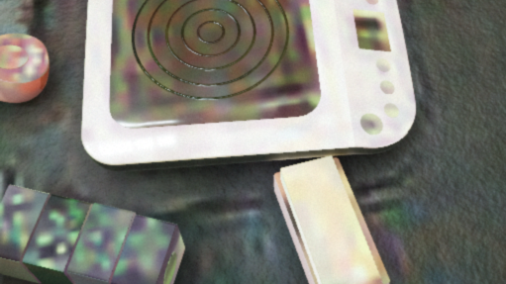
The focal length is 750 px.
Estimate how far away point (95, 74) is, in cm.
40.7
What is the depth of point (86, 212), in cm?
36.6
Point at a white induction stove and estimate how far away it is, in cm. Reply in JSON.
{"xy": [225, 33], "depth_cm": 42.4}
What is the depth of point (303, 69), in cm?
41.4
